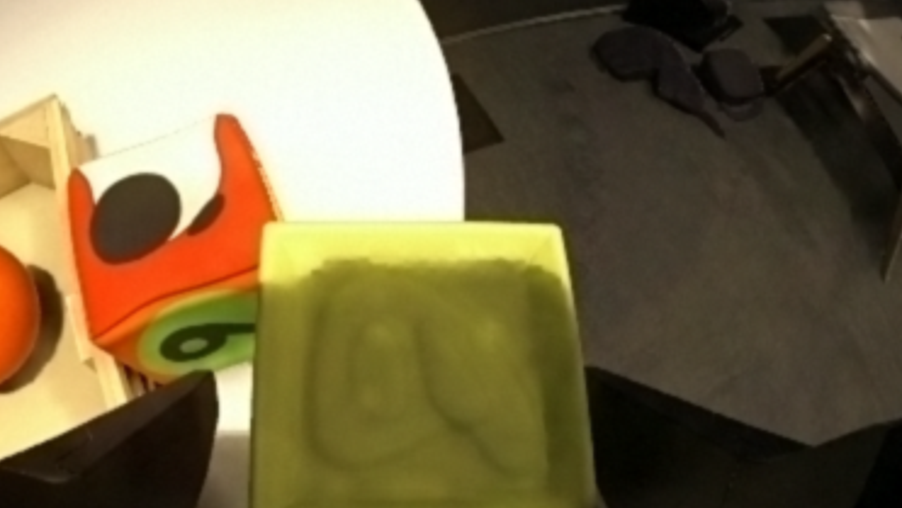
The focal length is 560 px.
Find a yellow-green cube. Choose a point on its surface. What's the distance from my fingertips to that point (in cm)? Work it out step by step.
Where the fingertips would meet: pixel (398, 394), depth ≈ 11.3 cm
Yellow-green cube: pixel (404, 431), depth ≈ 8.7 cm
Forward = object depth - fingertip depth = 8.7 - 11.3 = -2.6 cm
Right of the fingertips ≈ 0.0 cm
Down from the fingertips ≈ 0.2 cm
Total distance = √(forward² + right² + down²) = √((-2.6)² + 0.0² + 0.2²) = 2.6 cm
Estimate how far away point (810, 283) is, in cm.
113.5
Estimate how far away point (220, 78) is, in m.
0.32
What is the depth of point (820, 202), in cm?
123.9
